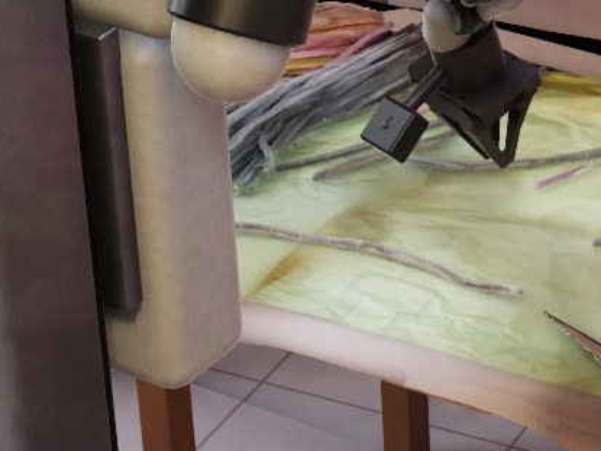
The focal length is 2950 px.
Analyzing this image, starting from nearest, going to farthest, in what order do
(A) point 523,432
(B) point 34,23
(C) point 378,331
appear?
(B) point 34,23
(C) point 378,331
(A) point 523,432

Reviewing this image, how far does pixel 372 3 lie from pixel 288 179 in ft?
2.122

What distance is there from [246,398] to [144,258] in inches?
43.10

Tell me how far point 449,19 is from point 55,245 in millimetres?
466

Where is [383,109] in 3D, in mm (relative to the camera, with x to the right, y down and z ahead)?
(67, -94, 2406)

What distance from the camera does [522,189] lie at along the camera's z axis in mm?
2547

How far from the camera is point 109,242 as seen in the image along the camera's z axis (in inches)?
81.31

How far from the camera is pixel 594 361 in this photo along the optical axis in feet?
7.582

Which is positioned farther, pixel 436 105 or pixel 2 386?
pixel 436 105

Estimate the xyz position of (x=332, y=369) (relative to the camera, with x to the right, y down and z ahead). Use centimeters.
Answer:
(3.5, 15.5, 319.8)

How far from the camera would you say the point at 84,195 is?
203.8 centimetres

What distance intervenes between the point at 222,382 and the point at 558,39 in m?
0.519

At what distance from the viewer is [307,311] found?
239.7cm

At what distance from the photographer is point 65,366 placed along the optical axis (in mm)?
2057

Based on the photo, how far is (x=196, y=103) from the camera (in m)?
2.044

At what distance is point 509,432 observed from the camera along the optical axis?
3077 millimetres
